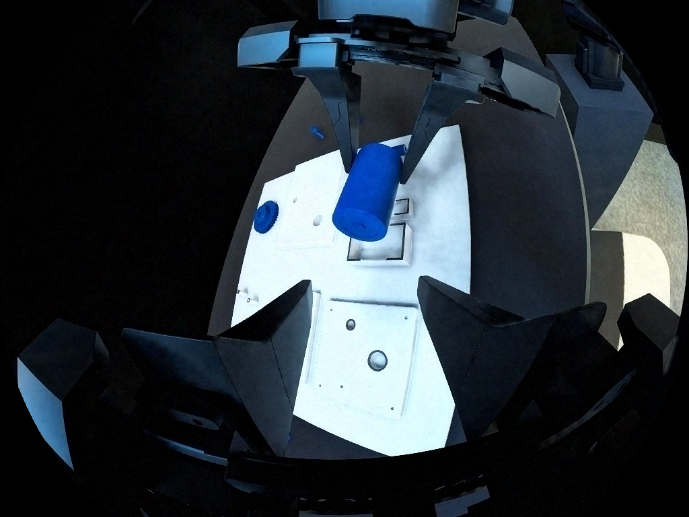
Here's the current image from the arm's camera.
the large blue cylinder seen at (374, 177) depth value (centimetres)	13
depth at pixel (384, 425) (centimetres)	20
line length the large blue cylinder seen at (374, 177) to pixel (443, 178) (centimetres)	15
pixel (493, 159) distance from lens (centimetres)	22
pixel (243, 382) z-depth (centimetres)	4
